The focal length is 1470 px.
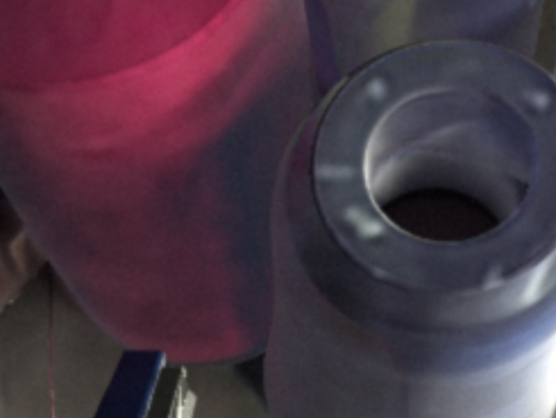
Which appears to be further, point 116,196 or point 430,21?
point 430,21

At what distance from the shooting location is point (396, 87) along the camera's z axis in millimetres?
150

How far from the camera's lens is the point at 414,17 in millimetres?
206

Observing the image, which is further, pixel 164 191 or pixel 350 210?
pixel 164 191

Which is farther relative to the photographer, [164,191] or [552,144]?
[164,191]

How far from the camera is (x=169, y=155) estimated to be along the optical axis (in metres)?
0.170

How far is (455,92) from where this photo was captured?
15.2 cm

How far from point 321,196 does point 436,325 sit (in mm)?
17

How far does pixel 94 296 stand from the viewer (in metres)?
0.221

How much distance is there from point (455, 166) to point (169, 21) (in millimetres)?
42

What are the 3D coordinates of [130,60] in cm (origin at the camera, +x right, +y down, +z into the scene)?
(-1.5, -1.5, 15.0)

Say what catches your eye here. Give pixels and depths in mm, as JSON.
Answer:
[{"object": "blue-grey thread cone", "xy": [455, 360], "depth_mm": 154}]

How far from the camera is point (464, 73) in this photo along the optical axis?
0.492ft

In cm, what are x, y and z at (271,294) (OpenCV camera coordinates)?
(-0.1, 1.3, 23.4)

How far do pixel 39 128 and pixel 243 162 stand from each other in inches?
1.26

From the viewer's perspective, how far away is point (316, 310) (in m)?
0.157

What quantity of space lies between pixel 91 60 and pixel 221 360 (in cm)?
10.6

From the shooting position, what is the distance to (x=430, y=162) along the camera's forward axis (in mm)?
173
